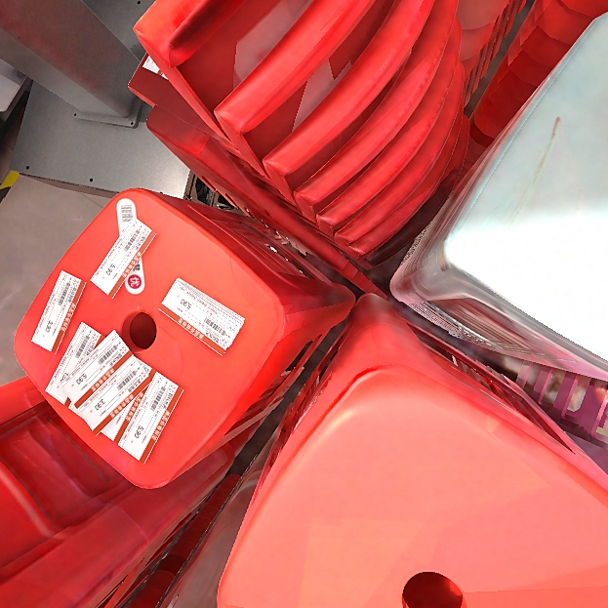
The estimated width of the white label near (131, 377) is 1.5 inches.
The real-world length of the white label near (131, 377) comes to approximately 3.6 inches.
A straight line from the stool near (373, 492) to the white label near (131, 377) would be 11.1 inches long.
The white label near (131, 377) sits 15.5 inches from the camera.
